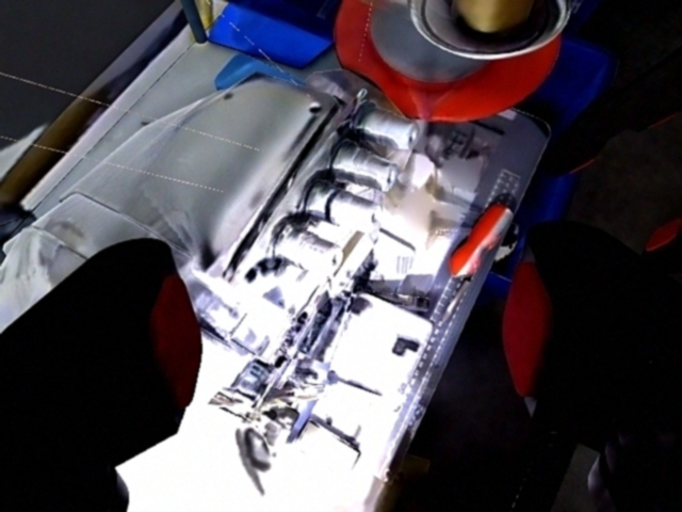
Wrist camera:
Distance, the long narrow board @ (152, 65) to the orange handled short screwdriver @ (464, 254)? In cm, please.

about 49.3 centimeters

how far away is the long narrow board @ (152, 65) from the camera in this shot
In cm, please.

about 58.5 centimeters

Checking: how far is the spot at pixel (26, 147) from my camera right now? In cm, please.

about 54.0 centimeters

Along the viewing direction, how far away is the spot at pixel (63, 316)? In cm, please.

about 10.5 centimeters

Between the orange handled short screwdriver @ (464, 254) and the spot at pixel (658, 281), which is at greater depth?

the orange handled short screwdriver @ (464, 254)

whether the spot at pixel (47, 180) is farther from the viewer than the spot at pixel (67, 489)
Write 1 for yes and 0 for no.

1

